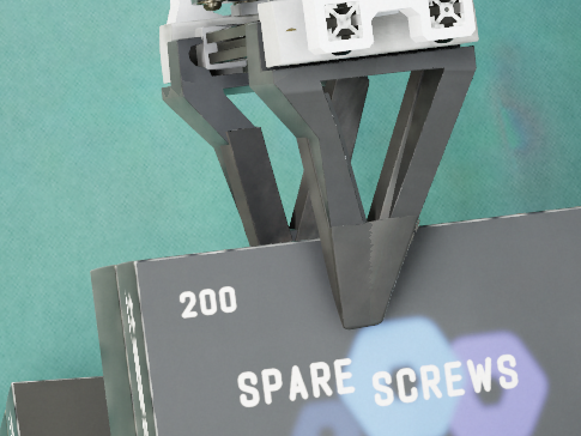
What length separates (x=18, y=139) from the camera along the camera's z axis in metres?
1.120

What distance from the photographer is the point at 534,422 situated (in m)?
0.930

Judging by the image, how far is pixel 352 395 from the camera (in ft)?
2.999

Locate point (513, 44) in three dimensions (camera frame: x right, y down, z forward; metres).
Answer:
(0.082, -0.064, 1.176)

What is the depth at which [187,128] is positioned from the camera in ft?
3.721

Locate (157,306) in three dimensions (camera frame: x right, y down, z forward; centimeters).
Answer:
(-3.8, 2.5, 89.8)

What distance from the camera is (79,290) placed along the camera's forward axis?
1.095m

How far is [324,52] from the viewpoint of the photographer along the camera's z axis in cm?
86.4

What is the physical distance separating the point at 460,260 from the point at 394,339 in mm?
31

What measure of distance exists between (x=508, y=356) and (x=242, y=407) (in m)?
0.082

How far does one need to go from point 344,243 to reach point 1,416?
20.8 centimetres

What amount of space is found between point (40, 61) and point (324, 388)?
0.267m

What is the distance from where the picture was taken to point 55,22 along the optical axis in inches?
45.11

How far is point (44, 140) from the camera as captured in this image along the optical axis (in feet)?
3.679

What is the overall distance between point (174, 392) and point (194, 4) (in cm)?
13.4

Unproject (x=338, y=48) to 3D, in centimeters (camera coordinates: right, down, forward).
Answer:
(1.3, -4.6, 86.4)

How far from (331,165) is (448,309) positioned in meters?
0.063

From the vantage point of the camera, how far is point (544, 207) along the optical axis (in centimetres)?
114.5
